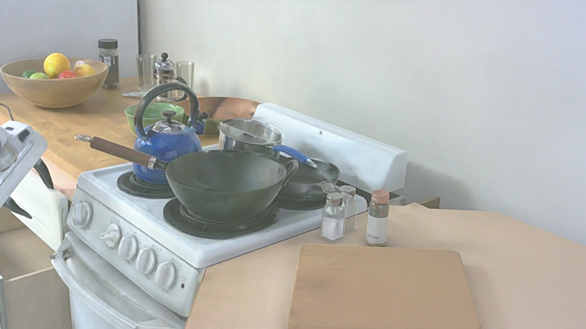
Query: Say which is nearer to the lens: the salt shaker at pixel (332, 208) or the spot at (29, 71). Return JSON.
Result: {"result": "salt shaker at pixel (332, 208)"}
Query: Say which is nearer to the lens: the spice jar at pixel (378, 214) or the spot at (33, 243). Return JSON.
Result: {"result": "spice jar at pixel (378, 214)"}
Query: Could you work out the distance between the spot at (475, 244) and the stove knob at pixel (79, 217), in m? A rough figure will do. Return JSON.
Result: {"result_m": 0.8}
